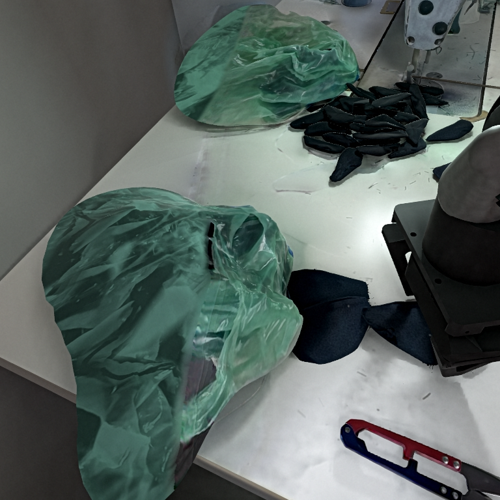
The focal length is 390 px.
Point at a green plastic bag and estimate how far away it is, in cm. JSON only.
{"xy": [263, 42], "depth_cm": 59.9}
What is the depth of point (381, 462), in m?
0.259
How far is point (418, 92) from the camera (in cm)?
54.9
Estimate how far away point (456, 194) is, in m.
0.188
